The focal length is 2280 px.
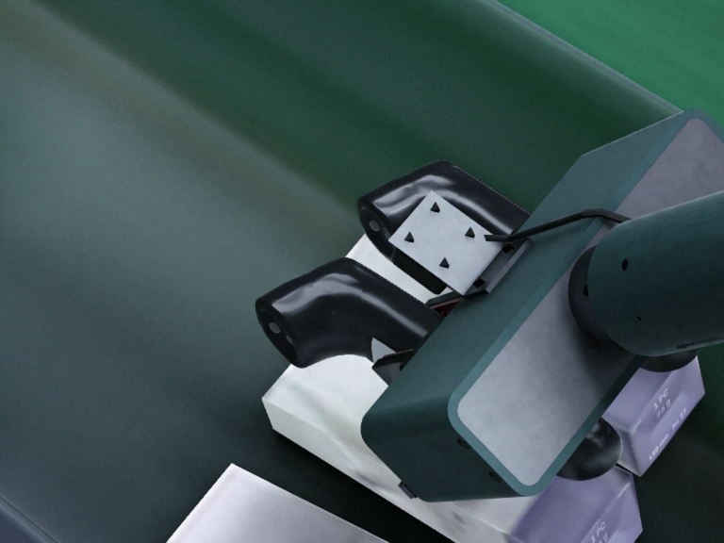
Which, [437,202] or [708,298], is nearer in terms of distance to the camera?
[708,298]

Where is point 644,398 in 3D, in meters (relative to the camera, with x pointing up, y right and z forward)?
(-0.053, 0.118, 0.948)

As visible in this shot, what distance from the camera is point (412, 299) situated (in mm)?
911

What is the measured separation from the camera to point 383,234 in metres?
0.985

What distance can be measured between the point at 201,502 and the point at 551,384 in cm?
24.1

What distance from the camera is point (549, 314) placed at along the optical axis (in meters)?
0.769

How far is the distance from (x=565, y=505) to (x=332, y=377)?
0.405ft

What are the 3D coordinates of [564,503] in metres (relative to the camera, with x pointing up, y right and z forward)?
(-0.094, 0.082, 0.921)

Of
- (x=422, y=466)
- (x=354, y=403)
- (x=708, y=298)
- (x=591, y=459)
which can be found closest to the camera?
(x=708, y=298)

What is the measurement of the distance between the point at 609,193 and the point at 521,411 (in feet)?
0.288

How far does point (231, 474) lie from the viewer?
0.965 meters

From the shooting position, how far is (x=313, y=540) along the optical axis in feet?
3.065

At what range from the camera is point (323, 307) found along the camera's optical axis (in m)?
0.911

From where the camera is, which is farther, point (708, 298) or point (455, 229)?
point (455, 229)

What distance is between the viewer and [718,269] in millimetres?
685

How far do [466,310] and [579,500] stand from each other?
5.43 inches

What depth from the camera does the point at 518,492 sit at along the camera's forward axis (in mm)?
754

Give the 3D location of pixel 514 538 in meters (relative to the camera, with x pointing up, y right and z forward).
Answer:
(-0.108, 0.061, 0.918)

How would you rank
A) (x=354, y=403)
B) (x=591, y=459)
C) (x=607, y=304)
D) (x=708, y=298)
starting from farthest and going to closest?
(x=354, y=403)
(x=591, y=459)
(x=607, y=304)
(x=708, y=298)

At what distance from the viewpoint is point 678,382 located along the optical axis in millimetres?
963

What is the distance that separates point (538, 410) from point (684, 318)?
0.238ft

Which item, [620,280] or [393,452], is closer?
[620,280]

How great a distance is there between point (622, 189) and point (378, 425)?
0.118 metres
